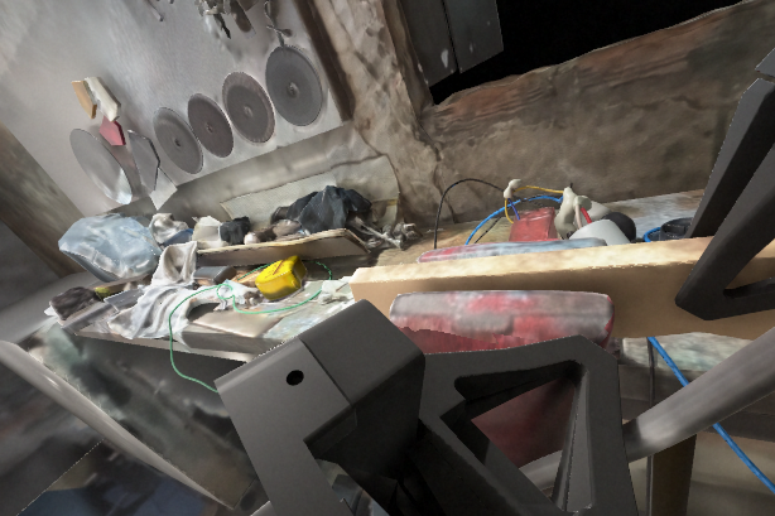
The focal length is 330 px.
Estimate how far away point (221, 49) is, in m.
0.530
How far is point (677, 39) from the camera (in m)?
0.360
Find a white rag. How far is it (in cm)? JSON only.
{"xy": [167, 281], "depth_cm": 64.1}
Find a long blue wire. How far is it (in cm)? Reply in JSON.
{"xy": [746, 461], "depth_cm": 19.7}
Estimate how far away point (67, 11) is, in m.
0.619
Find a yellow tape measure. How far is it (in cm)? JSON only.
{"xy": [277, 287], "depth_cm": 49.9}
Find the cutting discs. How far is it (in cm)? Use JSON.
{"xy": [288, 66], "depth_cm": 49.1}
